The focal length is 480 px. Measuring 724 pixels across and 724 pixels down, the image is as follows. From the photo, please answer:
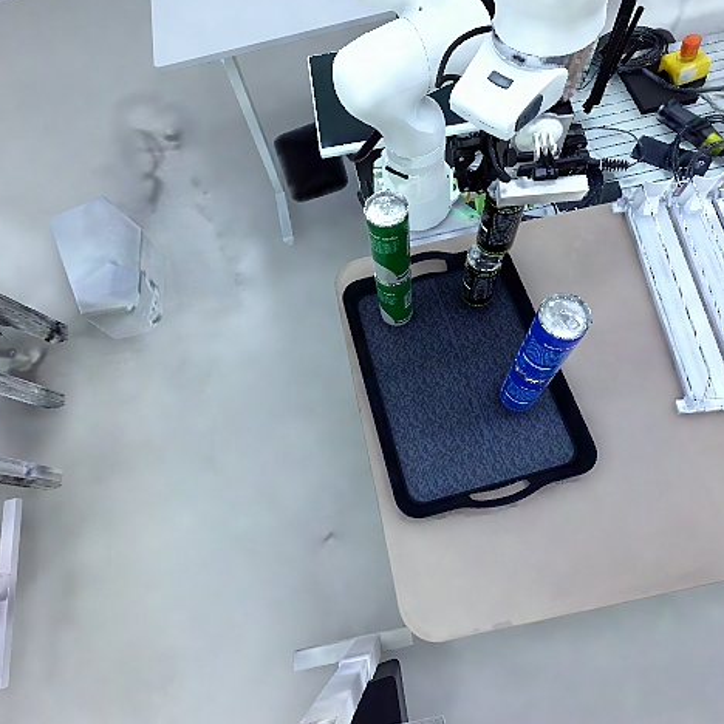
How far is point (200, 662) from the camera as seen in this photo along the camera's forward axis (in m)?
1.472

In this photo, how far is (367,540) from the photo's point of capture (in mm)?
1536

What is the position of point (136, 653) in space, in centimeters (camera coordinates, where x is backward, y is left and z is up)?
(-150.3, 69.5, -90.1)

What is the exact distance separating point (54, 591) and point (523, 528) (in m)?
1.639

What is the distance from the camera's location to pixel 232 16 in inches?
48.00

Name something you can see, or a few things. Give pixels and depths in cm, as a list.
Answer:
- green soda can (382, 245): 57.6 cm
- blue water can (519, 398): 65.2 cm
- emergency stop button (684, 65): 102.9 cm
- black soda can (483, 271): 67.6 cm

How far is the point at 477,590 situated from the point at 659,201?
70.9 centimetres

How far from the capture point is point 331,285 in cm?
189.0

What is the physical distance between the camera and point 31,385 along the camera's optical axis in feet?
5.249

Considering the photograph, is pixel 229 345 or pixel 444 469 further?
pixel 229 345

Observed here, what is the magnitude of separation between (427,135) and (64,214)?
173.2 centimetres

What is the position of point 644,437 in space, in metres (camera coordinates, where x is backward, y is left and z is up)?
(-0.679, -0.407, -0.108)

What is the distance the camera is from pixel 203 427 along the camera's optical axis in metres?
1.741

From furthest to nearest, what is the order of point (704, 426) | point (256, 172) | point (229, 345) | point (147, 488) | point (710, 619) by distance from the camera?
point (256, 172) → point (229, 345) → point (147, 488) → point (710, 619) → point (704, 426)

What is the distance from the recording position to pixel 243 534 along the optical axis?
159.0 centimetres

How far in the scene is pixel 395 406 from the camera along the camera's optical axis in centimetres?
73.5

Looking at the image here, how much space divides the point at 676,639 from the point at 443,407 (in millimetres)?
1215
